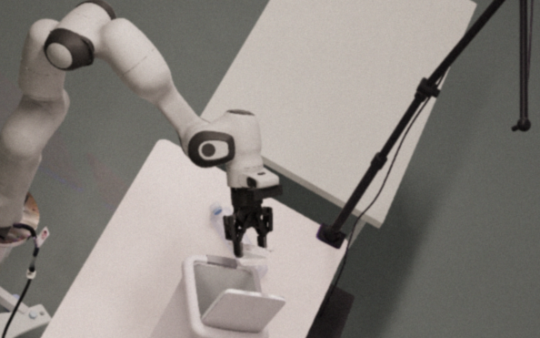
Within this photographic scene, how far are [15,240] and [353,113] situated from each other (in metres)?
1.287

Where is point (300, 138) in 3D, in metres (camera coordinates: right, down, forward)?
(0.089, -0.087, 5.494)

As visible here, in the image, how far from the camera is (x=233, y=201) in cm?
445.5

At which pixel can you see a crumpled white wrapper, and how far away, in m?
(250, 257), 4.449 m

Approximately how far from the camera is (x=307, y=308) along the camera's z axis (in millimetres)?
5056

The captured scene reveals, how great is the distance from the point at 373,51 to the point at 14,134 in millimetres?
1689

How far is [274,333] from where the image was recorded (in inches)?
194.74

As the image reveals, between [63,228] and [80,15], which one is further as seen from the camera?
[63,228]

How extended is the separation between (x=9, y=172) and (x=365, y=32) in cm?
163.8

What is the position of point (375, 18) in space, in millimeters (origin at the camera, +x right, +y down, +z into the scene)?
(334, -477, 6018)

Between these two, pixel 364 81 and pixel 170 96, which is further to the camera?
pixel 364 81

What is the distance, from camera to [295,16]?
19.244 ft

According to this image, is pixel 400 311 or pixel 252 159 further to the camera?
pixel 400 311

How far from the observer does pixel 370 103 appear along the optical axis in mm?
5728

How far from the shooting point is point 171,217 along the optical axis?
16.672 feet

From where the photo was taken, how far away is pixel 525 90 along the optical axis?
4.304 m

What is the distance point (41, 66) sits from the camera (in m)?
4.452

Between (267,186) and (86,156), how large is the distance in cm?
188.9
